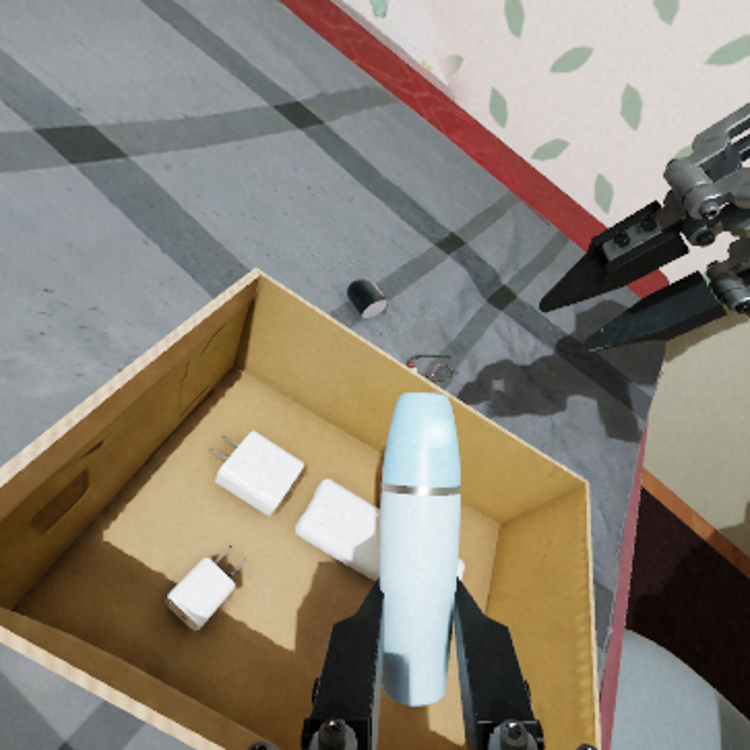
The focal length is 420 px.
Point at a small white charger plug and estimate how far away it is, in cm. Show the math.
Position in the image: (211, 583)
Opposite edges: (192, 568), (224, 600)
Size in the image = √((224 − 192)² + (600 − 568)²) = 45 px
Real size ≈ 2.8 cm
Distance = focal length × real size / size in the image = 420 × 2.8 / 45 = 26.1 cm
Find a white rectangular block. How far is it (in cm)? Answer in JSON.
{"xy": [350, 536], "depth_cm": 31.4}
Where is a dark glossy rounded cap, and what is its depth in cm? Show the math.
Position in the image: (364, 298)
Opposite edges: (354, 281), (378, 313)
Size in the image = √((378 − 354)² + (313 − 281)²) = 40 px
Real size ≈ 4.6 cm
Distance = focal length × real size / size in the image = 420 × 4.6 / 40 = 48.3 cm
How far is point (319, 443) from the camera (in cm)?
36.3
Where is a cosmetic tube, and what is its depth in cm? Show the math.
Position in the image: (416, 620)
Opposite edges: (380, 549), (458, 549)
Size in the image = 458 − 380 = 78 px
Real size ≈ 2.4 cm
Distance = focal length × real size / size in the image = 420 × 2.4 / 78 = 12.9 cm
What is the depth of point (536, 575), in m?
0.316
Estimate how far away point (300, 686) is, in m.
0.262
